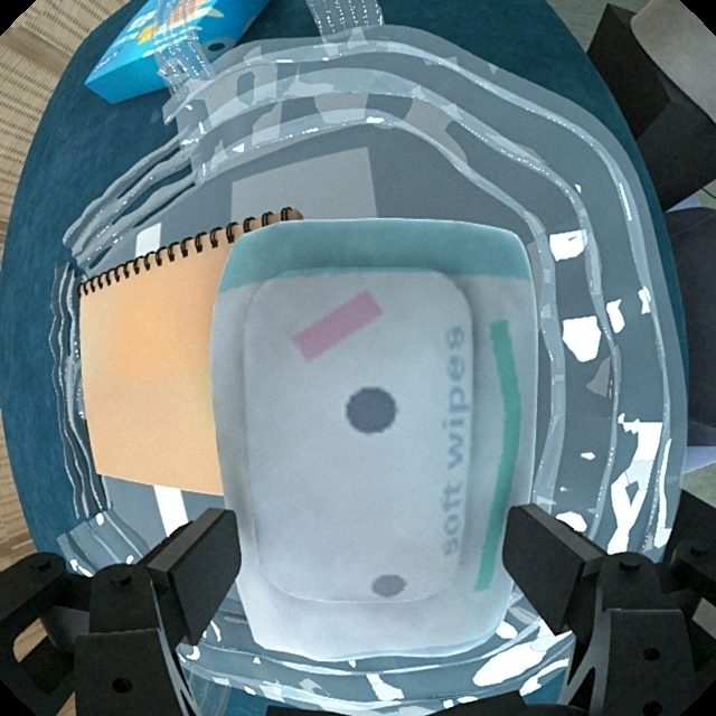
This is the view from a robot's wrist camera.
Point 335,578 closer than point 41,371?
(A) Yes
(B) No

(A) Yes

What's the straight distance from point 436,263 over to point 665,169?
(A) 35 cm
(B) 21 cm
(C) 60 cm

(A) 35 cm

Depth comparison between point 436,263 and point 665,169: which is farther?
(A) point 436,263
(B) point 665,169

(B) point 665,169

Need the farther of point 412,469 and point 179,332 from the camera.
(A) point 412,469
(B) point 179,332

(B) point 179,332

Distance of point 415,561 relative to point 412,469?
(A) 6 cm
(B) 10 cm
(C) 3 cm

(C) 3 cm

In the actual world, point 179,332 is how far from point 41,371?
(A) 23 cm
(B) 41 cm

(A) 23 cm

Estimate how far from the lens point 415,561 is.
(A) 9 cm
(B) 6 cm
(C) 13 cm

(A) 9 cm

